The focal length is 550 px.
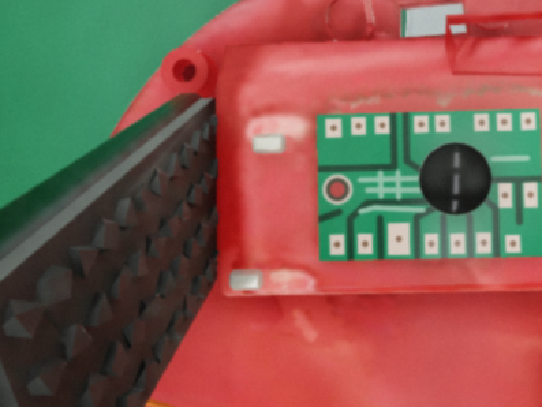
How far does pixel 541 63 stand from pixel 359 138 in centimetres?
2.9

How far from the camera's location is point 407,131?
7.6 cm

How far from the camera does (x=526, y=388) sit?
87 millimetres

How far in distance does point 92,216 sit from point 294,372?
0.170 feet

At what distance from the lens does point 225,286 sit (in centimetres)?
8.7

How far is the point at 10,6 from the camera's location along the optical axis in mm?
188

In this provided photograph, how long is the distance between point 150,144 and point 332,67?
2.8 cm

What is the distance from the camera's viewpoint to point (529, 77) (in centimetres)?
7.3

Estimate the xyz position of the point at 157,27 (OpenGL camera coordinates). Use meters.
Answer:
(-0.031, 0.052, -0.173)

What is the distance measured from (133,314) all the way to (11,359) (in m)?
0.02

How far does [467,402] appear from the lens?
9.0cm

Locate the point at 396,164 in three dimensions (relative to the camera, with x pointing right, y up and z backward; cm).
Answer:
(1.8, 0.6, -7.7)

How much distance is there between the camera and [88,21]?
180 mm

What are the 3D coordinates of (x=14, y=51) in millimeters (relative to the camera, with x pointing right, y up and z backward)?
(-73, 47, -189)

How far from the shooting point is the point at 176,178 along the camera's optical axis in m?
0.07

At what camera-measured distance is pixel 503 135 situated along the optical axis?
73mm
